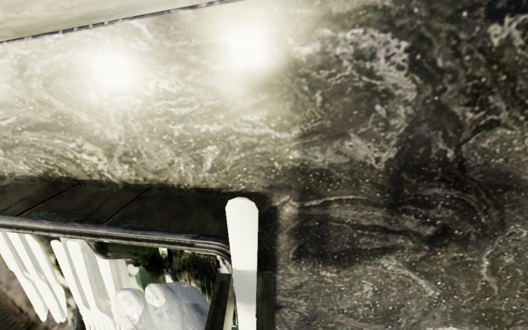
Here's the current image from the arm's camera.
**Question:** Are my finger tips less than 10 cm off from the disposable fork seen at x=77, y=253?
**Answer:** No.

